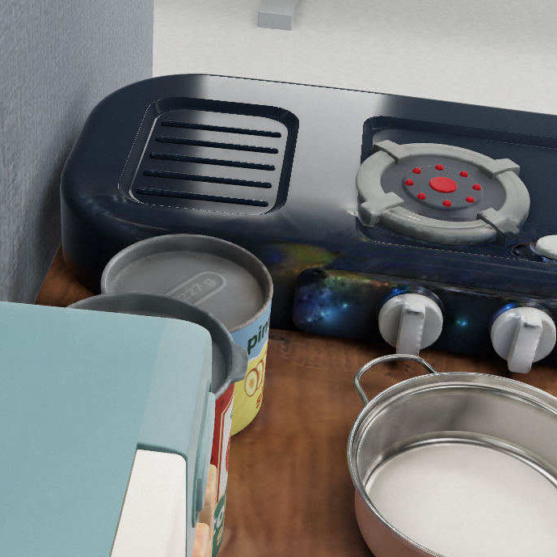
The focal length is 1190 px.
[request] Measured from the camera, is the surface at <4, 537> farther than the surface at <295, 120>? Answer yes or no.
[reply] No
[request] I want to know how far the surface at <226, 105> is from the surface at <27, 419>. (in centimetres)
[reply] 37.0
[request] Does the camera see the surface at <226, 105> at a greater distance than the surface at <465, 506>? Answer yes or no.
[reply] Yes
